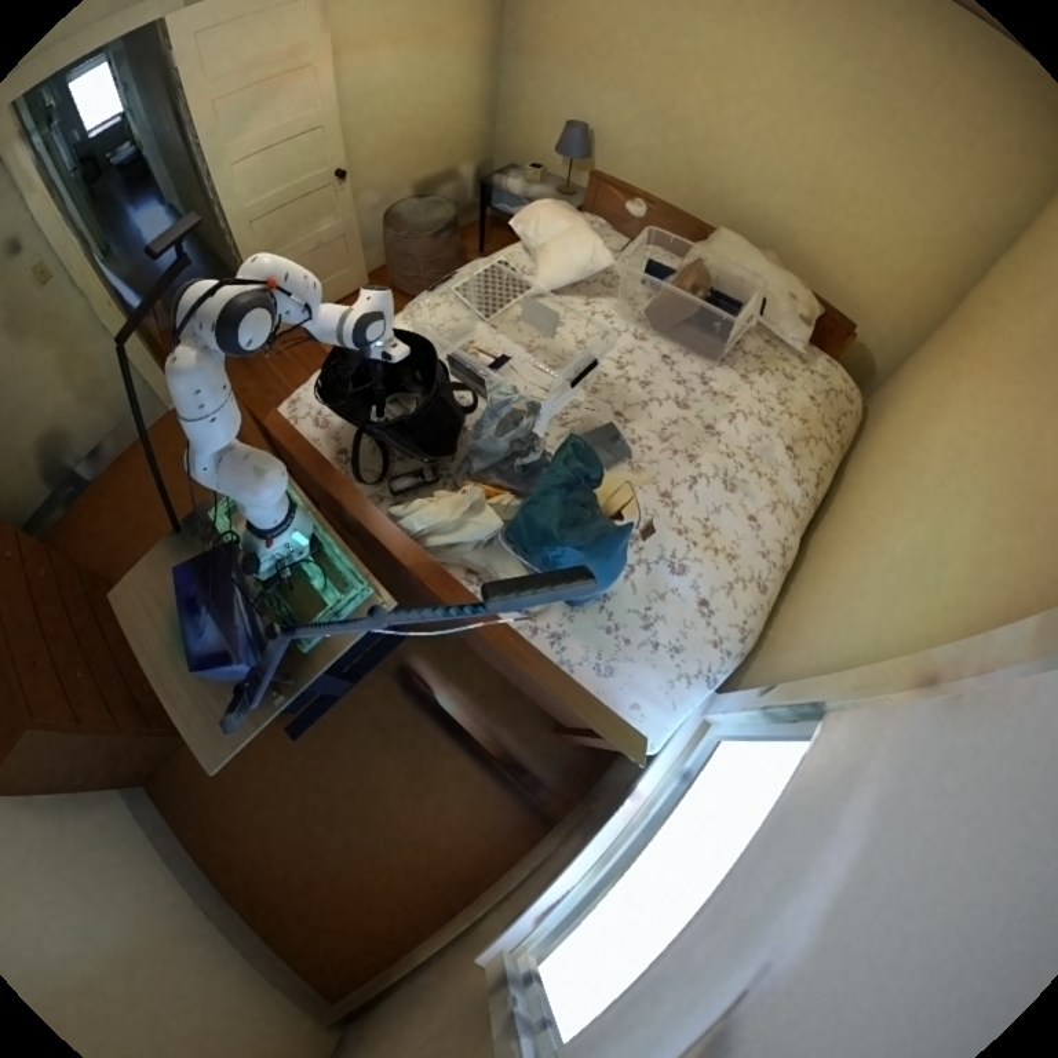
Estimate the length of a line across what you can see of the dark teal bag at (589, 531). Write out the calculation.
Actual span ≈ 26.4 cm
Edge pixels: (535, 489), (626, 561)
Span in pixels = √((626 - 535)² + (561 - 489)²) = 116 px
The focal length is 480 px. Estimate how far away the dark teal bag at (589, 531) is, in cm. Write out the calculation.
Distance from the camera = focal length · actual span / span in pixels = 480 · 26.4 / 116 = 109.2 cm
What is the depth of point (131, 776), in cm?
134.8
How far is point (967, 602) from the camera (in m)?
0.588
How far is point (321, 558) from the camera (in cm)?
118.5
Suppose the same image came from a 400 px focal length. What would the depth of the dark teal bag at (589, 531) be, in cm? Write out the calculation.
Distance from the camera = focal length · actual span / span in pixels = 400 · 26.4 / 116 = 91.0 cm
